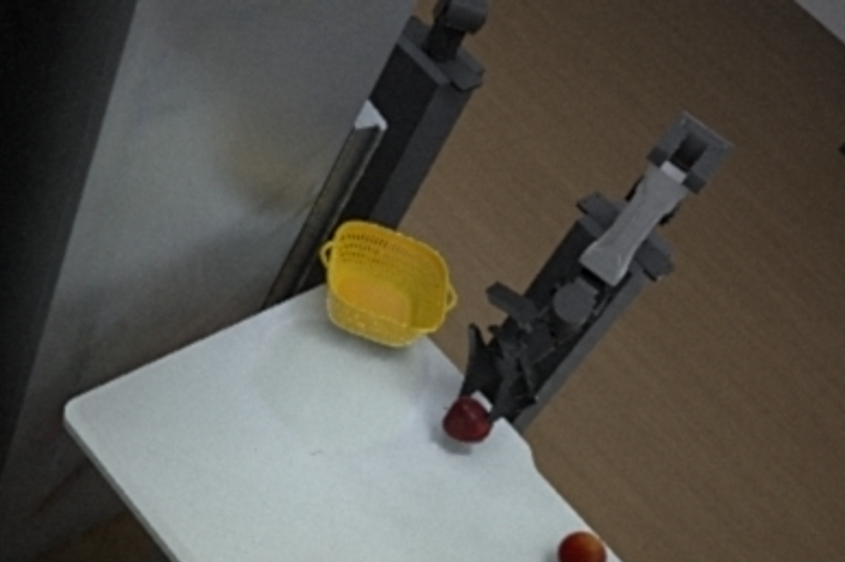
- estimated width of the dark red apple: 0.2 feet
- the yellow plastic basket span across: 0.7 feet
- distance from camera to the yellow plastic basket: 6.2 feet
